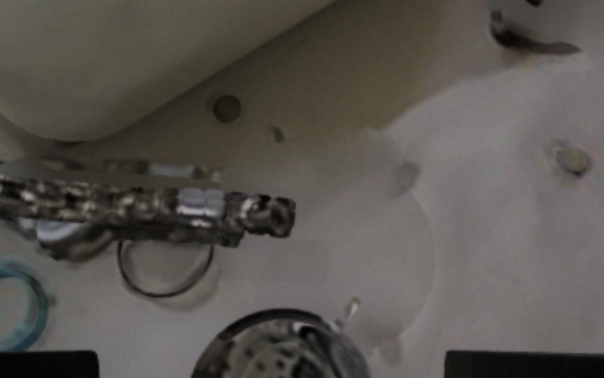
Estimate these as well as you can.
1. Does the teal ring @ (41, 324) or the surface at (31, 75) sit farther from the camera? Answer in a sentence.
Measured from the camera, the farther of the teal ring @ (41, 324) and the surface at (31, 75) is the teal ring @ (41, 324).
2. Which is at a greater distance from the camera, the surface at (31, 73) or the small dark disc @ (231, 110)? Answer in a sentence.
Of the two, the surface at (31, 73) and the small dark disc @ (231, 110), the farther is the small dark disc @ (231, 110).
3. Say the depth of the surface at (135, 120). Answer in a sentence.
Measured from the camera, the surface at (135, 120) is 0.138 m away.
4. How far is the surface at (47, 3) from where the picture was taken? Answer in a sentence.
The scene depth at the surface at (47, 3) is 0.110 m.
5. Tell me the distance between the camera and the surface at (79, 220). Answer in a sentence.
The surface at (79, 220) lies at roughly 0.131 m from the camera.
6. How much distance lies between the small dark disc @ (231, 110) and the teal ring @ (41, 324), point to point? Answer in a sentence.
The straight-line distance between the small dark disc @ (231, 110) and the teal ring @ (41, 324) is 0.059 m.
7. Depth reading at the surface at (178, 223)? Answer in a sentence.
The camera sees the surface at (178, 223) at a depth of 0.130 m.
